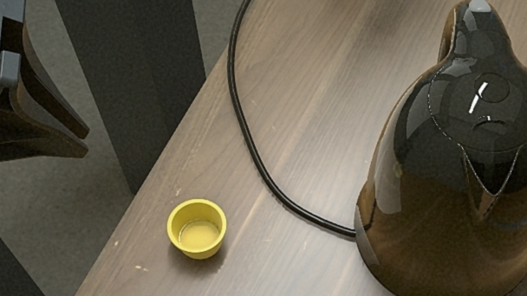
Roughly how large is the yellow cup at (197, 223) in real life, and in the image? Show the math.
Actual size: about 5.4 cm
Endpoints: (183, 253), (209, 201)
Size in pixels = sqrt((209 - 183)^2 + (253 - 201)^2) = 58 px
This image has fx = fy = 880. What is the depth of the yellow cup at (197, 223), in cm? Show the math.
Depth = focal length * actual size / size in pixels = 880 * 5.4 / 58 = 81.9 cm
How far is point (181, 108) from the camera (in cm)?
152.6
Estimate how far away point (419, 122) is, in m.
0.653
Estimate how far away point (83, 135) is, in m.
0.593
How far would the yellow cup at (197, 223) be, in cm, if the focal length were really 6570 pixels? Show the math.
Depth = focal length * actual size / size in pixels = 6570 * 5.4 / 58 = 611.7 cm
